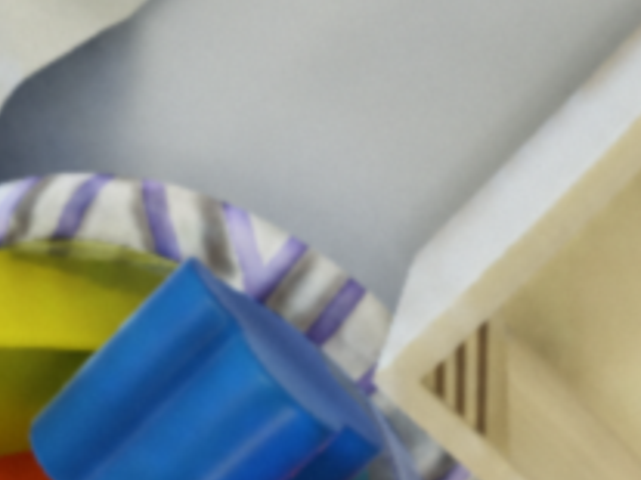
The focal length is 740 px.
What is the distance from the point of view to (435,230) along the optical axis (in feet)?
0.48

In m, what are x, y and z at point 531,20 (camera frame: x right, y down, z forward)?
(0.040, -0.042, 0.133)

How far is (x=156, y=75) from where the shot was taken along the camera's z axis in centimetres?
15.1

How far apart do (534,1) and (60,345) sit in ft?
0.34

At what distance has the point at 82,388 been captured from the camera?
10.7 cm

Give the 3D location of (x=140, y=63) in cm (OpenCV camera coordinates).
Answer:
(-3.8, -3.8, 15.1)

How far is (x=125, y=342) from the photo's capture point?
107mm

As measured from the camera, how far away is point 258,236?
0.11m

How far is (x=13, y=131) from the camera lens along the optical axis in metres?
0.16

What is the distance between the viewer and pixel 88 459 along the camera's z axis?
10.4cm

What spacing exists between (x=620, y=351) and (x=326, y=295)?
6.7cm

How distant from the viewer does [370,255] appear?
150 millimetres
